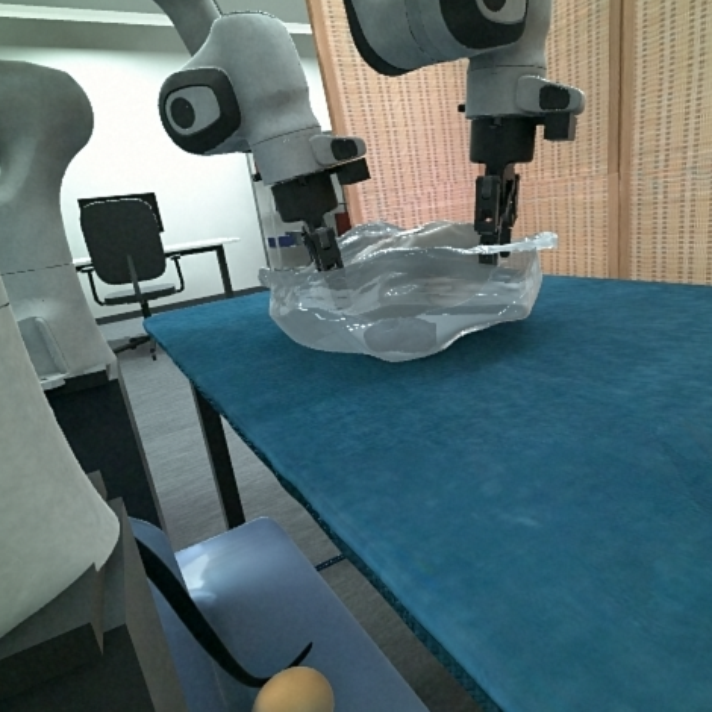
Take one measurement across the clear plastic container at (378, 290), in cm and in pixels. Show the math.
Real size ≈ 35.6 cm
Edges: (260, 283), (534, 300)
Size in pixels = √((534 − 260)² + (300 − 283)²) = 275 px
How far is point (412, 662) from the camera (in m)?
1.006
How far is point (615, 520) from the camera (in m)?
0.270
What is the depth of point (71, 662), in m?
0.222
